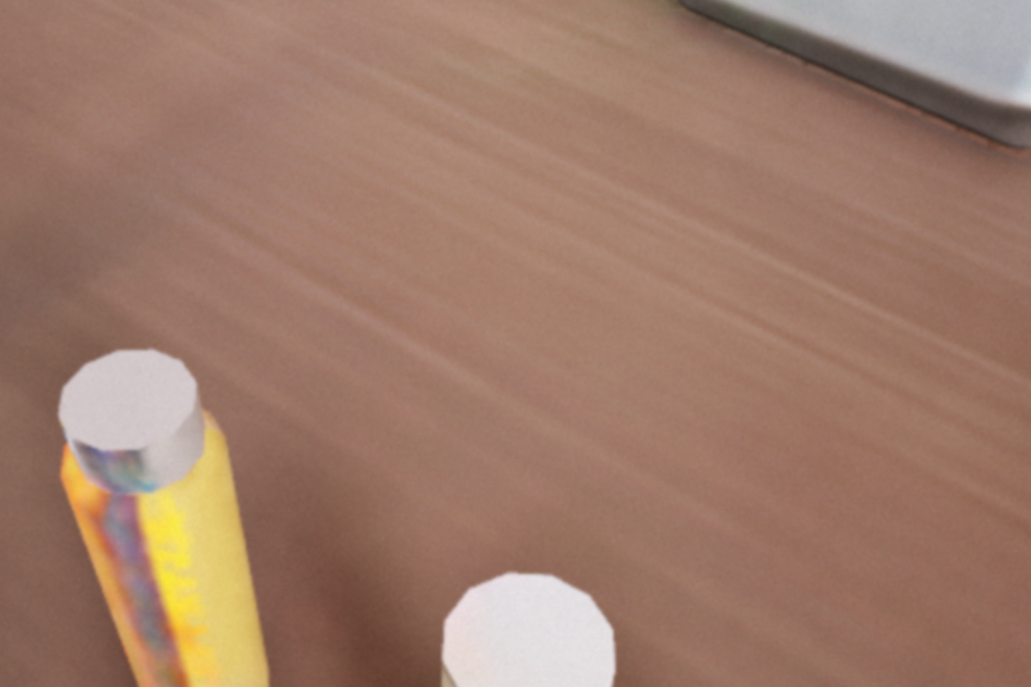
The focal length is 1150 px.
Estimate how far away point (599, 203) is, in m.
0.223
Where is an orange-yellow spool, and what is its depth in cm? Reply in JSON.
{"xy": [164, 470], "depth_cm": 10.2}
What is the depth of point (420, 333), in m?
0.197
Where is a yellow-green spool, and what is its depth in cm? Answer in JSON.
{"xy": [544, 646], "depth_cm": 9.0}
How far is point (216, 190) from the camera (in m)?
0.220
